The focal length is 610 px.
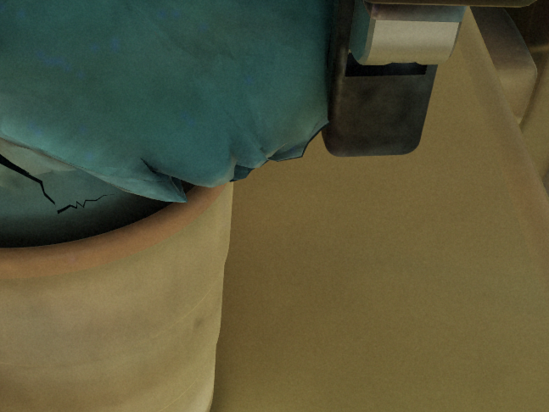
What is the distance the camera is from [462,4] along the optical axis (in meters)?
0.096

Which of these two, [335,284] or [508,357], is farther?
[335,284]

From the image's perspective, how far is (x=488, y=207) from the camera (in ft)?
1.223

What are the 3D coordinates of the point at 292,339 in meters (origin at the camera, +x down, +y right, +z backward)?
(0.063, 0.008, -0.286)

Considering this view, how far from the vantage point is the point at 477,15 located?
1.443m

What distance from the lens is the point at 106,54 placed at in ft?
0.367

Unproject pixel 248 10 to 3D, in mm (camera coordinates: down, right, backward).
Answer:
(-38, -5, -120)

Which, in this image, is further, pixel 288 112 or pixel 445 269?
pixel 445 269

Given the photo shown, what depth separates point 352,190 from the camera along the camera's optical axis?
38.1 centimetres

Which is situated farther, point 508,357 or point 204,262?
point 508,357

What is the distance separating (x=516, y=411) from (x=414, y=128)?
0.176 metres

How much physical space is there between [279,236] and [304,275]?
0.034 meters

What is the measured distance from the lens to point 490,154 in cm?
41.9

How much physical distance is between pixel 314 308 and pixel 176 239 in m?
0.161

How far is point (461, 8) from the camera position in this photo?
0.356 feet

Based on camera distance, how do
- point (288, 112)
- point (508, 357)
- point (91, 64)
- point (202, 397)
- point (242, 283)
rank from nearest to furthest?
point (91, 64)
point (288, 112)
point (202, 397)
point (508, 357)
point (242, 283)

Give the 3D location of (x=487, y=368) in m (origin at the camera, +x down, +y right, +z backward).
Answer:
(0.074, 0.097, -0.279)

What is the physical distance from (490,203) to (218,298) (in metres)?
0.231

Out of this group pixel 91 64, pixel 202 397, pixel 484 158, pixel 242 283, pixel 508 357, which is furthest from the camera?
pixel 484 158

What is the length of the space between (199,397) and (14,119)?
0.144 metres

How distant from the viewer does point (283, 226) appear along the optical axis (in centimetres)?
35.0

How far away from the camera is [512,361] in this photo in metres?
0.282

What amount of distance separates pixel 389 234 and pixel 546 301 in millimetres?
87
